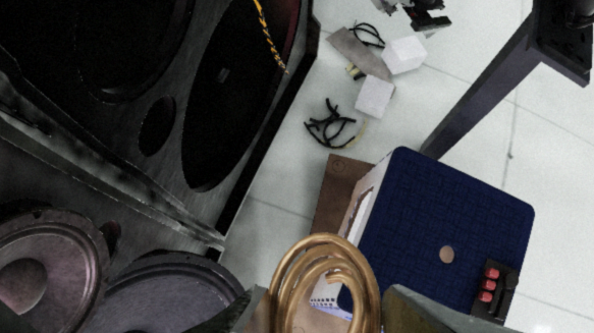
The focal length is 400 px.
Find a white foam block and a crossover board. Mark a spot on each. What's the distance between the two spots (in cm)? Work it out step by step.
White foam block: pixel (371, 97), depth ≈ 86.8 cm
Crossover board: pixel (492, 290), depth ≈ 50.6 cm
Difference in the image plane ≈ 38.5 cm
Depth difference = 86.8 - 50.6 = 36.2 cm
Straight-line distance = √(difference in the image plane² + depth difference²) = √(38.5² + 36.2²) = 52.8 cm
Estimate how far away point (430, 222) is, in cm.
52.8
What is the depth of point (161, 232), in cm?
53.7
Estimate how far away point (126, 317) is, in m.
0.585
